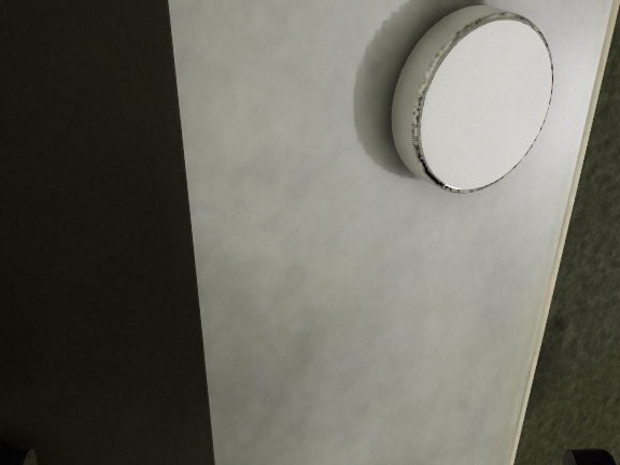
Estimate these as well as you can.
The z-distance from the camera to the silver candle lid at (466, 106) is 29 cm.
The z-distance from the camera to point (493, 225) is 34 cm.
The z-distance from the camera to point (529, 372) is 40 cm.
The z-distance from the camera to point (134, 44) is 13 cm.
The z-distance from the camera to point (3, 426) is 14 cm.
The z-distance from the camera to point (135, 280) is 14 cm.
